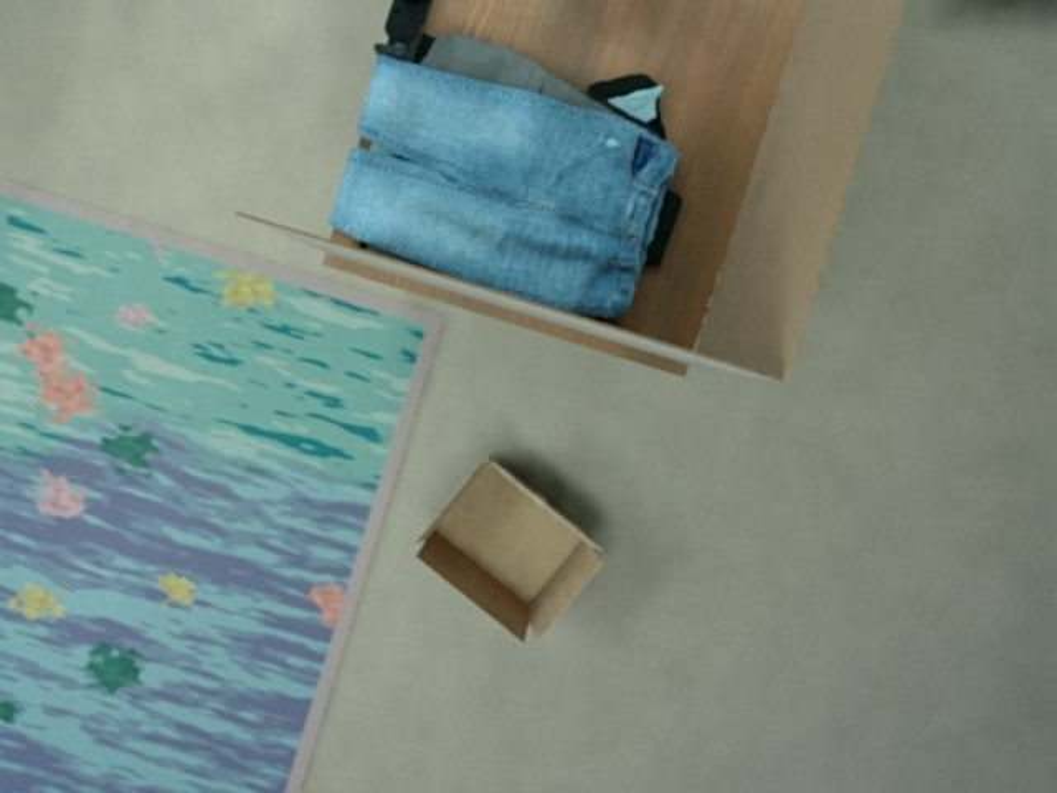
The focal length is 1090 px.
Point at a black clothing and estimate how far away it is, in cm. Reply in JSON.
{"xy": [658, 253], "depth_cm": 230.5}
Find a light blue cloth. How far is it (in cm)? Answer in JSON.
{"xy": [638, 104], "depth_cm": 227.8}
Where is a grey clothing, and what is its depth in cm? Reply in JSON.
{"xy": [463, 55], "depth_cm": 227.1}
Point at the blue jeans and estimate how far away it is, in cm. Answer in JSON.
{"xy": [592, 187], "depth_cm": 226.1}
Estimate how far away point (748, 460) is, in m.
3.095
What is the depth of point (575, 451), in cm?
308.7
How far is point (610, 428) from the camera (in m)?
3.084
